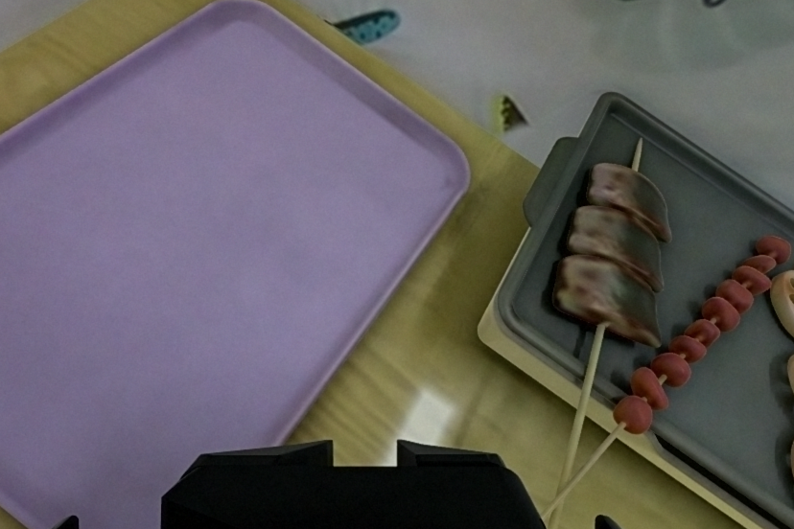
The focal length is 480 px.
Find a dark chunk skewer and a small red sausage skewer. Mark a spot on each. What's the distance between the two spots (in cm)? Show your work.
Dark chunk skewer: pixel (623, 232), depth ~ 25.7 cm
Small red sausage skewer: pixel (675, 375), depth ~ 22.7 cm
Difference across the image ~ 6.9 cm
Depth difference = 25.7 - 22.7 = 3.0 cm
Distance = sqrt(difference across the image**2 + depth difference**2) = sqrt(6.9**2 + 3.0**2) = 7.5 cm
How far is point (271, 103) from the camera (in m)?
0.326
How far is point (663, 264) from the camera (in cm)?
27.8
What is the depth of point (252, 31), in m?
0.348
